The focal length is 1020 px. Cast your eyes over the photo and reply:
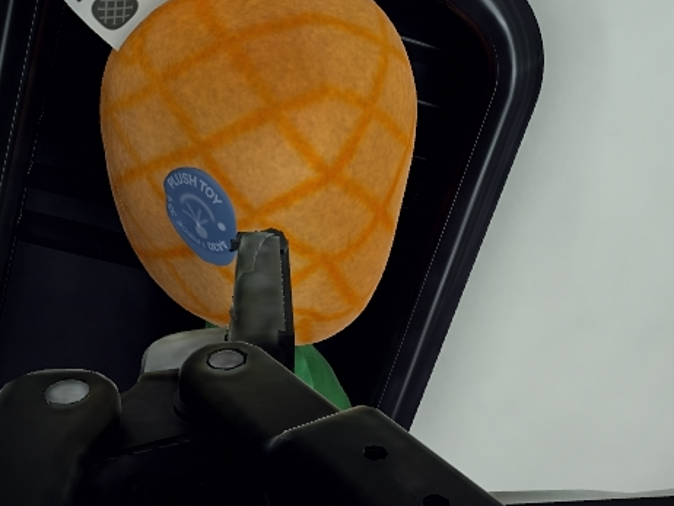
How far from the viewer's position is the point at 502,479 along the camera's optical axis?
1.242ft

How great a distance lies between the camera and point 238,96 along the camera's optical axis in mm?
229

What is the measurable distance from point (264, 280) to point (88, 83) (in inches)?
6.96

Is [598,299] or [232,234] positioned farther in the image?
[598,299]

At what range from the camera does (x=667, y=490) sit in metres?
0.109

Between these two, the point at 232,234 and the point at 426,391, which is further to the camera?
the point at 426,391

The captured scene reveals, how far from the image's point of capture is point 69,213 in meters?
0.320

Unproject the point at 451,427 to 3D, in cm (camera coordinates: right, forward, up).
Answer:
(4.1, 36.8, -6.2)

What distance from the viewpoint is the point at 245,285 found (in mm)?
146

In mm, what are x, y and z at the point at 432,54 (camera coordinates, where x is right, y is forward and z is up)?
(29, 309, 60)

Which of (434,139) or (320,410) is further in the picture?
(434,139)

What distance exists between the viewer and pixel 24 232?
320 millimetres

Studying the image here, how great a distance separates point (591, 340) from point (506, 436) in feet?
0.153

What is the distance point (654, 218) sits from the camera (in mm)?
341

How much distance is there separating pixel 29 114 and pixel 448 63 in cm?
12.5

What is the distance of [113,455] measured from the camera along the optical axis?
115 millimetres

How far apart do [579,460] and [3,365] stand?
0.206m
